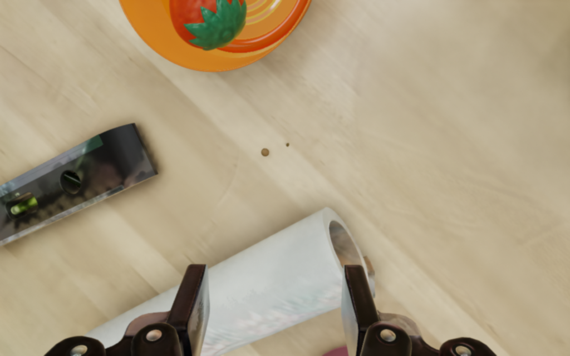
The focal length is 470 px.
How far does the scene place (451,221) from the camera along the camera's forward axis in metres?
0.286

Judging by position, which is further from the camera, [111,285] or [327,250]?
[111,285]

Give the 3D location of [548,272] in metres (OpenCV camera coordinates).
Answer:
(0.155, 0.056, 0.277)

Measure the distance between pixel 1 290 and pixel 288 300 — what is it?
283 mm

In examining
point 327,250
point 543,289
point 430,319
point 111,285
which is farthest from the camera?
point 111,285

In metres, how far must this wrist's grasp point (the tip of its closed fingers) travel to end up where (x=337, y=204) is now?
0.135

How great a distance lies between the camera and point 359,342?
0.137 metres

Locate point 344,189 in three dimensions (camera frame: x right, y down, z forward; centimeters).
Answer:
(3.8, 0.8, 30.1)

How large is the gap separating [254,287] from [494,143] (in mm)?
162

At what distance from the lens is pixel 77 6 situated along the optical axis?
0.327 m

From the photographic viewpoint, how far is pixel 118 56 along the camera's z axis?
1.070 ft

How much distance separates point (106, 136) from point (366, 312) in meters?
0.245

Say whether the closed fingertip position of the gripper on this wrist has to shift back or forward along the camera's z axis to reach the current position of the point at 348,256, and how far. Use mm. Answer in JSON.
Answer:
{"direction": "forward", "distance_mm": 124}

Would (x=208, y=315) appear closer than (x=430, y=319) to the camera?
Yes

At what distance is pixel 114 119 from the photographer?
338 millimetres

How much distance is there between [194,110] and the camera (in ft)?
1.046

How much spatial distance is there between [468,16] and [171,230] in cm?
24.0

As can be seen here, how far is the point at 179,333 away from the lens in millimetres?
136

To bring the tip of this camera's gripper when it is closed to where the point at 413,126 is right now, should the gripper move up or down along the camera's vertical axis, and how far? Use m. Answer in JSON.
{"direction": "up", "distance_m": 0.069}

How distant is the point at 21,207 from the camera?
364 mm

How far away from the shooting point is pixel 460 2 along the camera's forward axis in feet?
0.853

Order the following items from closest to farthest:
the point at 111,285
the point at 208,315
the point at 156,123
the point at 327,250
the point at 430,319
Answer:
the point at 208,315 → the point at 327,250 → the point at 430,319 → the point at 156,123 → the point at 111,285

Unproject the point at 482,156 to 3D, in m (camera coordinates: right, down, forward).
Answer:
(0.115, -0.012, 0.274)

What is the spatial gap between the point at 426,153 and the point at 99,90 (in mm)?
229

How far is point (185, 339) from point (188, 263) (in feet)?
0.702

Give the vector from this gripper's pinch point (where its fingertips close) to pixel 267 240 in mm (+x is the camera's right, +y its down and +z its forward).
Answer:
(-7, 0, 113)

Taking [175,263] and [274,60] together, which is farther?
[175,263]
